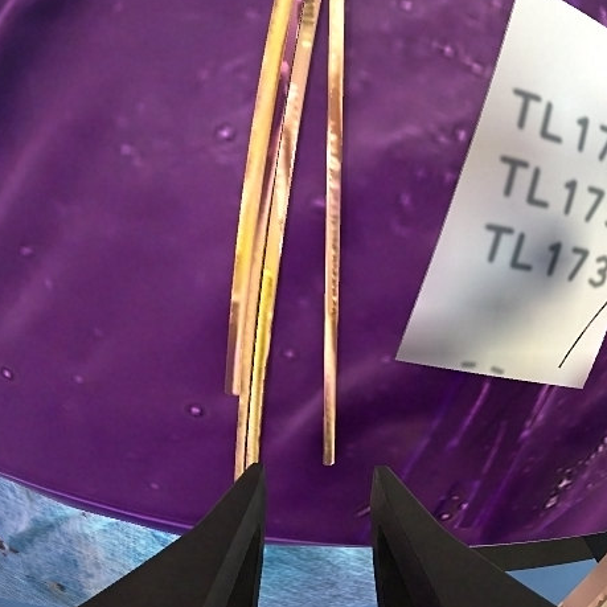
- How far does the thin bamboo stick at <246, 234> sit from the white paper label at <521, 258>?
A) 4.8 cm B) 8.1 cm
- B
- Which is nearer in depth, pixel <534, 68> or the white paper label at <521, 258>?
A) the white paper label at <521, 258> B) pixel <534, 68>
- B
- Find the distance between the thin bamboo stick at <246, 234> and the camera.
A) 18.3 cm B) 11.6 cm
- B
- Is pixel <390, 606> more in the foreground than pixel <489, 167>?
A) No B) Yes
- B
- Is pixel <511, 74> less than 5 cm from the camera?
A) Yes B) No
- B
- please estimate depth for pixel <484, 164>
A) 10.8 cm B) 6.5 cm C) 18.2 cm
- A
